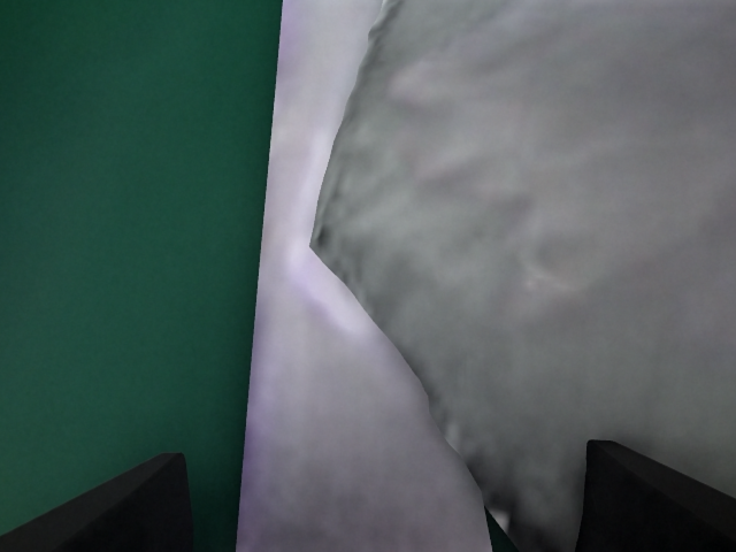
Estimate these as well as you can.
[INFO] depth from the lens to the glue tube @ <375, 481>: 95 mm
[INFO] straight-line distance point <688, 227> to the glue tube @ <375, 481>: 49 mm
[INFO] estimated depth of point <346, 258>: 102 mm
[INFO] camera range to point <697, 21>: 96 mm
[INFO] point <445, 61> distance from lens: 110 mm
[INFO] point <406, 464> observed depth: 97 mm
